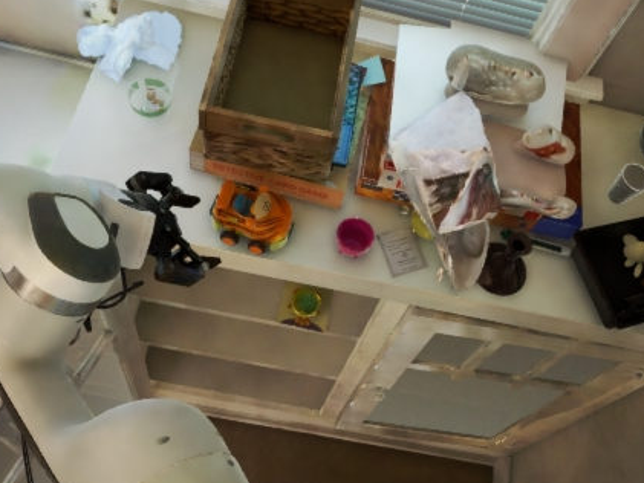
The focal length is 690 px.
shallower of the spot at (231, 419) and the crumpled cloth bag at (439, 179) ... The crumpled cloth bag at (439, 179).
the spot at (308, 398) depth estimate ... 76.7 in.
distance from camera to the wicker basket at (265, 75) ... 44.8 in.
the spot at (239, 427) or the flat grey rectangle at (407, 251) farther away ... The spot at (239, 427).
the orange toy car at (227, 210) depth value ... 40.6 in.
